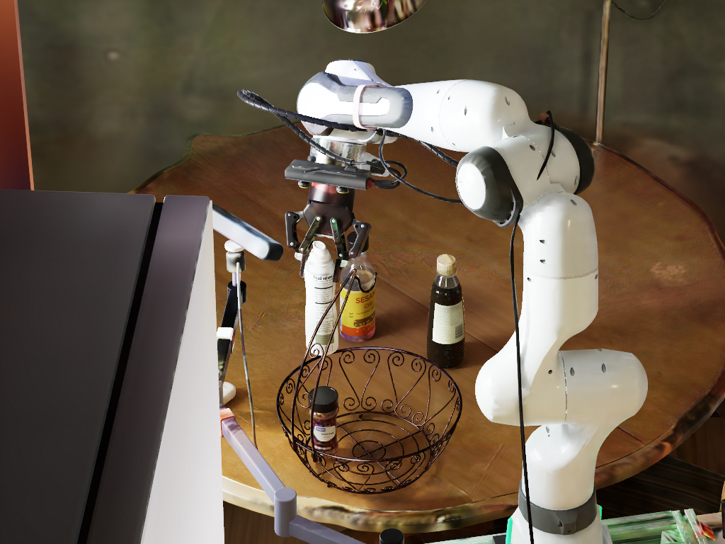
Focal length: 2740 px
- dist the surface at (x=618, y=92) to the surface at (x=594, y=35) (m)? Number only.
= 0.14
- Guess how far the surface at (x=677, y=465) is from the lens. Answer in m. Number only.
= 4.94
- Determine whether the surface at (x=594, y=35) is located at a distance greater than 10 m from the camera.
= no
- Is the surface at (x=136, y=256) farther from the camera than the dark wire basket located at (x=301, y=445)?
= no
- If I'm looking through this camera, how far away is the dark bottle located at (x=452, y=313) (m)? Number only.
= 4.65
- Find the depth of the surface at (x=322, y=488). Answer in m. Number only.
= 4.46
